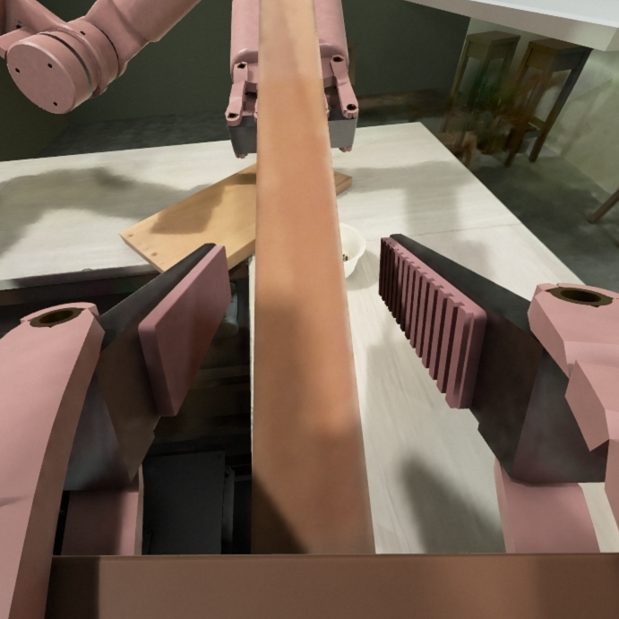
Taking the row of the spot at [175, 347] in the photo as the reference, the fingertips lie above it.
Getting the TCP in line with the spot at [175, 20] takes 14 cm to the left and 19 cm up.
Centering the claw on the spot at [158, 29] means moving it 16 cm to the left and 18 cm up.
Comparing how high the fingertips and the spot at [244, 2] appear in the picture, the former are lower.
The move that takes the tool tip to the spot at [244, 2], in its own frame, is 4 cm to the left, 15 cm up and 20 cm forward.
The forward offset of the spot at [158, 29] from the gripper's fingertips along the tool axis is 34 cm.
